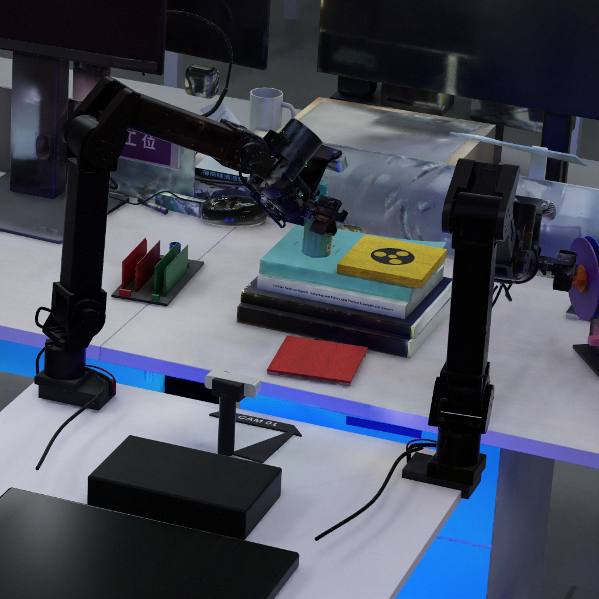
The estimated distance from the black mouse at pixel (x=219, y=214) to the spot at pixel (x=207, y=149) is 0.68 meters.
The black mouse at pixel (x=219, y=214) is at a depth of 4.22 meters.
Seen from the camera, the white book at pixel (x=344, y=299) lies at a depth of 3.81 meters.
The distance between the camera and the red rectangular panel at pixel (x=334, y=364) comes out to 3.71 meters.
The spot at pixel (x=167, y=532) is at a depth of 3.18 meters.
